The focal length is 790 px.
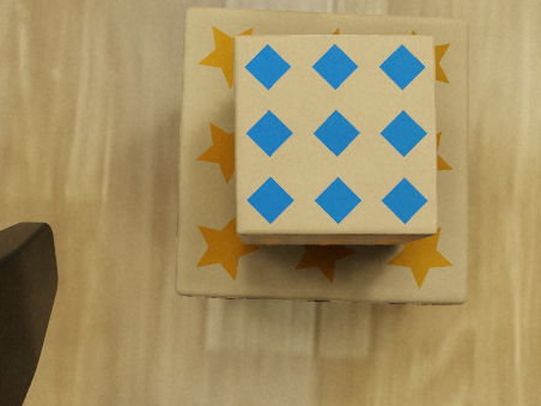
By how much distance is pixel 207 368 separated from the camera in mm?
195

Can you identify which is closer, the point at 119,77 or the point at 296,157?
the point at 296,157

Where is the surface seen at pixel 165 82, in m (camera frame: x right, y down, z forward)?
(-0.026, -0.030, 0.201)

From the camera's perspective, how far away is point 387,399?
195mm

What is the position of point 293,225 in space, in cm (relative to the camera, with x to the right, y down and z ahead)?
(0.3, 0.3, 11.4)

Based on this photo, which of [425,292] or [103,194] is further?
[103,194]

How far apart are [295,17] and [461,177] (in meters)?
0.043

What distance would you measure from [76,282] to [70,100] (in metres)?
0.046

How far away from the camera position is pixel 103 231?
0.649 feet

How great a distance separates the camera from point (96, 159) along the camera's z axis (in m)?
0.200

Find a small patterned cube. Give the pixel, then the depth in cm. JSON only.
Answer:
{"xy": [296, 114], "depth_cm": 11.6}

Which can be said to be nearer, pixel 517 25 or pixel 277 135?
pixel 277 135

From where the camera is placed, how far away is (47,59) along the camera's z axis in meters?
0.202

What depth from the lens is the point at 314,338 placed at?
0.196 metres

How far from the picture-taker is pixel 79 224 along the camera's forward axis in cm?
19.8

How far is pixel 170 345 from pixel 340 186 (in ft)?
0.315

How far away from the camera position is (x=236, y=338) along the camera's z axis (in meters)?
0.196

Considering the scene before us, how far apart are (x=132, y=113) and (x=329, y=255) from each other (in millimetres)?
80
